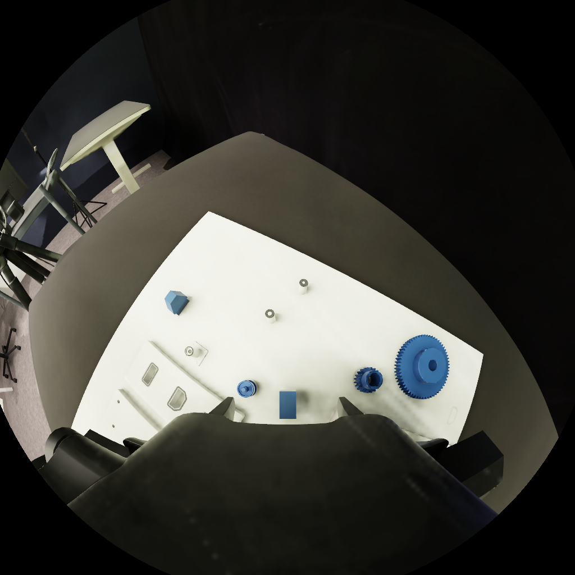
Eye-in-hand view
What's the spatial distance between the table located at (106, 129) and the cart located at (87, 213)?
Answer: 20.3 in
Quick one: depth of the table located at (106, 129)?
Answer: 23.4 in
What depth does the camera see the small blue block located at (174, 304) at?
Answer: 6.9 in
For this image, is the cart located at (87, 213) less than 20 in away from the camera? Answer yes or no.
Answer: No
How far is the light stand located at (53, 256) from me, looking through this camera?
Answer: 10.3 in
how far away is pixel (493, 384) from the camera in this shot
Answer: 6.2 in
